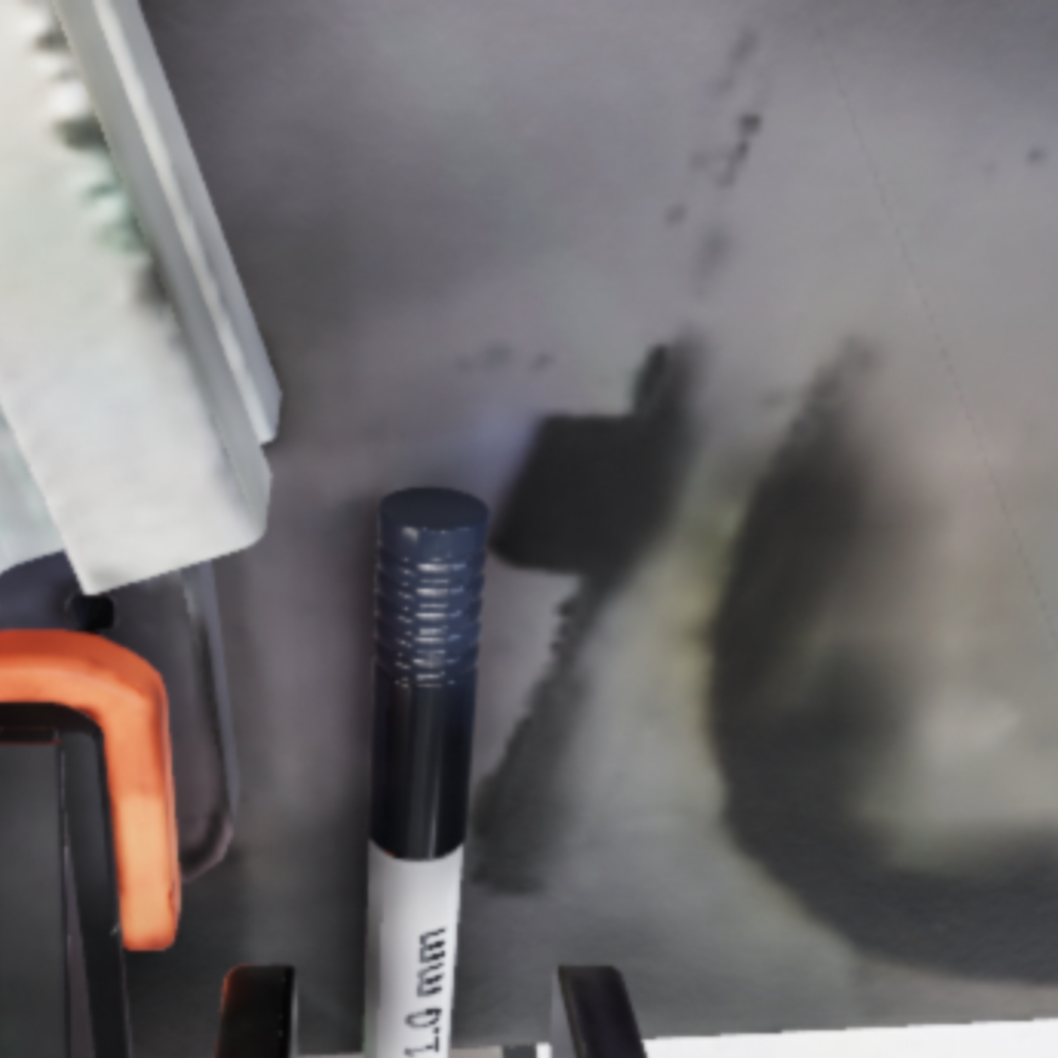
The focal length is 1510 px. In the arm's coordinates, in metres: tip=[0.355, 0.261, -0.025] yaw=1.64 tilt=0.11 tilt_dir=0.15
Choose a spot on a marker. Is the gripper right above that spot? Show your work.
Marker: at (400, 976)
Going straight down, the gripper lands at: (415, 875)
Error right in the image ≈ -0.002 m
Error up in the image ≈ -0.016 m
Image right, in the arm's axes = (cos(yaw), sin(yaw)) = (cos(1.64), sin(1.64)) = (-0.069, 0.998)
Image up, in the arm's axes = (-sin(yaw), cos(yaw)) = (-0.998, -0.069)
Move = error right × image right + error up × image up = -0.002 × (-0.069, 0.998) + (-0.016) × (-0.998, -0.069) = (0.016, -0.001) m
Target = tip + move = (0.355, 0.261) + (0.016, -0.001) = (0.371, 0.260) m
Length of the move = √(0.016² + (-0.001)²) = 0.016 m
Lined up (within 0.02 m)? 0.016 < 0.02, so yes
